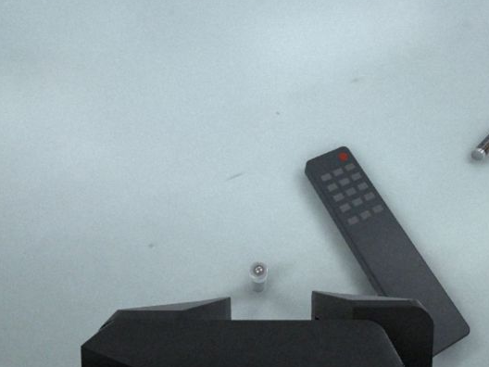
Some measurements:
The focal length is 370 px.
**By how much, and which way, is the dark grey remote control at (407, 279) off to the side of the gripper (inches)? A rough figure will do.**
Right by 3 inches

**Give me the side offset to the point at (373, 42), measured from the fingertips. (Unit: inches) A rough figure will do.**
Right by 4 inches

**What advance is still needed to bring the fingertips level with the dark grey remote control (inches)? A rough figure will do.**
3 inches

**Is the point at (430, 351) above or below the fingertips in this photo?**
Below

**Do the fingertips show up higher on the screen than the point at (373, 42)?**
No

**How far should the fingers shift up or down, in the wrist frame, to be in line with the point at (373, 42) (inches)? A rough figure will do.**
Up by 7 inches

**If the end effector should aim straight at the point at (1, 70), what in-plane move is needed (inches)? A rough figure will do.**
Left by 9 inches / up by 5 inches

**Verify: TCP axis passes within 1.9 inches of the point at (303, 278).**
Yes

